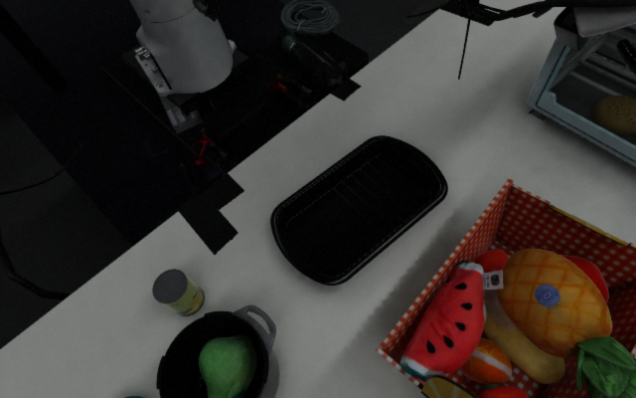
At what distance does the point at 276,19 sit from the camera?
3.051 feet

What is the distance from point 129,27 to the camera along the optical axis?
982mm

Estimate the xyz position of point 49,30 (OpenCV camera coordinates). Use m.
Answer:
(-0.711, -0.446, 1.016)

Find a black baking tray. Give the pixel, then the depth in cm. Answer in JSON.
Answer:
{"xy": [365, 180], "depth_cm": 59.5}

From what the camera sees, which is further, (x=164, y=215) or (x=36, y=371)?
(x=164, y=215)

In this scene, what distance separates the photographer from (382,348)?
1.228 feet

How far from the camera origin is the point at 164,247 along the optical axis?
575 millimetres

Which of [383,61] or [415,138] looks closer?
[415,138]

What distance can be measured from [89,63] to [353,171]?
0.736m

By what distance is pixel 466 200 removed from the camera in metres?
0.560

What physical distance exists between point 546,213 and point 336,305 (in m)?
0.275

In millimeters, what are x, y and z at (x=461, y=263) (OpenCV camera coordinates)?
(159, 71, 424)

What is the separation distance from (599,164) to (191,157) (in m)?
0.676

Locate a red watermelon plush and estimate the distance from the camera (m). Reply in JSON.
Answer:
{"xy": [457, 313], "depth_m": 0.375}

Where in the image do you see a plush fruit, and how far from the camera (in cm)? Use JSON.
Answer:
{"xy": [557, 307], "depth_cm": 33.7}

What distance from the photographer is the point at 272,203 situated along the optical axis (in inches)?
23.41

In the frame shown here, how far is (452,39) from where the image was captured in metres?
0.747

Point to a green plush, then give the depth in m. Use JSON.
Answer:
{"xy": [221, 370], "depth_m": 0.414}

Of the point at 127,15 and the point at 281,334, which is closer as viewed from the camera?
the point at 281,334

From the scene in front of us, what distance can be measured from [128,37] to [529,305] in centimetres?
103.2

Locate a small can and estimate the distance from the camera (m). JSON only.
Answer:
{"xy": [176, 293], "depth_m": 0.469}

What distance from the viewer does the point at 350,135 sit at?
648 millimetres
